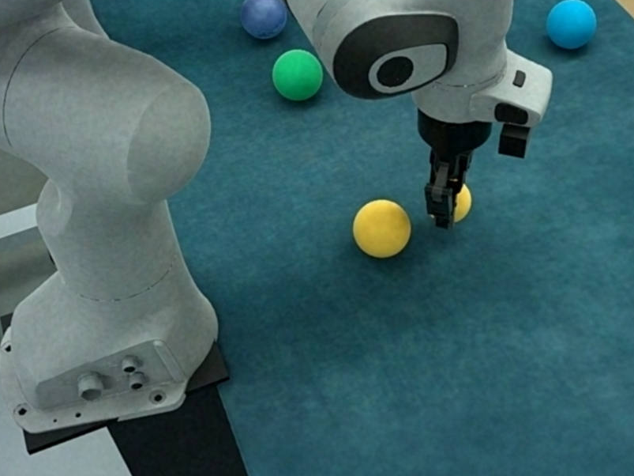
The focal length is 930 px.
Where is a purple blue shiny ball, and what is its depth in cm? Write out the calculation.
Position in the image: (259, 6)
Edges: (240, 15), (286, 15)
Size in pixels = 286 - 240 = 46 px
True size ≈ 6.2 cm
Depth = focal length · true size / size in pixels = 930 · 6.2 / 46 = 125.3 cm
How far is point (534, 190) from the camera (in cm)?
108.2
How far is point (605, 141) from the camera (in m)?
1.128
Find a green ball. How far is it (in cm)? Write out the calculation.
Position in the image: (306, 80)
Edges: (279, 57), (315, 93)
Size in pixels = √((315 - 279)² + (93 - 57)²) = 51 px
True size ≈ 6.4 cm
Depth = focal length · true size / size in pixels = 930 · 6.4 / 51 = 116.7 cm
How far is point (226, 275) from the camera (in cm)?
102.2
